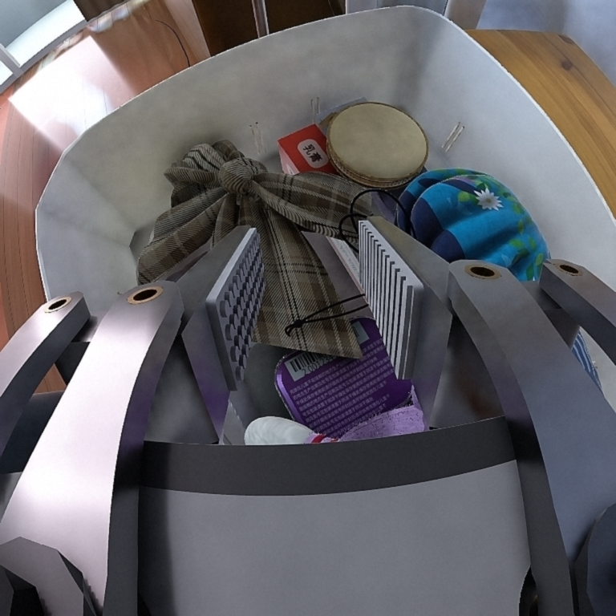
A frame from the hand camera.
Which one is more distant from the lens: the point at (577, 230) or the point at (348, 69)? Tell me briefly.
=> the point at (348, 69)
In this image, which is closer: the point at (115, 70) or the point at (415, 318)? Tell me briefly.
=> The point at (415, 318) is closer.
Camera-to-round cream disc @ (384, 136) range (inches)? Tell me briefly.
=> Roughly 5.3 inches.
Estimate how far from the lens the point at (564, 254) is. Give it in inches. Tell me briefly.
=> Close to 5.4 inches.
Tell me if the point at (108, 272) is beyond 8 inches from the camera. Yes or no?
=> no
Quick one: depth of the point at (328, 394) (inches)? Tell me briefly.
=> It's about 5.2 inches away.
